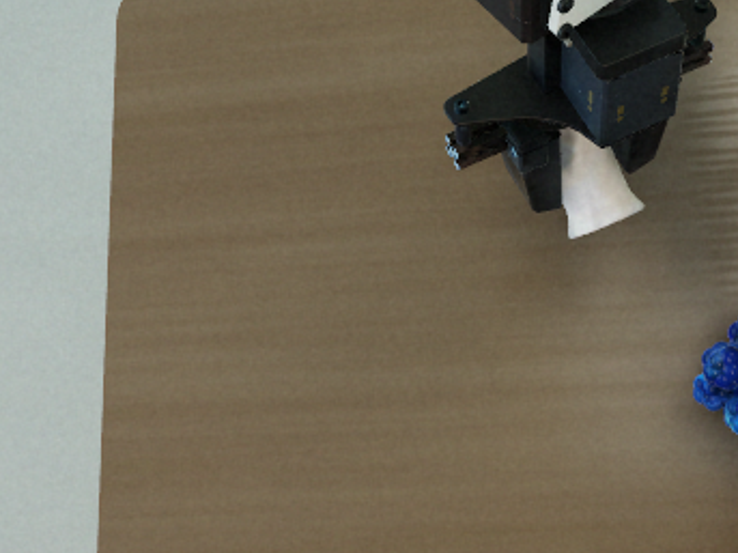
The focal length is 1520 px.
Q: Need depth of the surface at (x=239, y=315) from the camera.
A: 610 mm
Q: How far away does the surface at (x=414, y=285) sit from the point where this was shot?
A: 602 mm
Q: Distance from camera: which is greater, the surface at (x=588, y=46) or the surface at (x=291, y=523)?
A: The surface at (x=291, y=523)
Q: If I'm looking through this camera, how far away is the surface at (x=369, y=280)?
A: 605 mm
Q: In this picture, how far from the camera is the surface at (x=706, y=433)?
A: 567 mm
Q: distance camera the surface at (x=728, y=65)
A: 605 mm
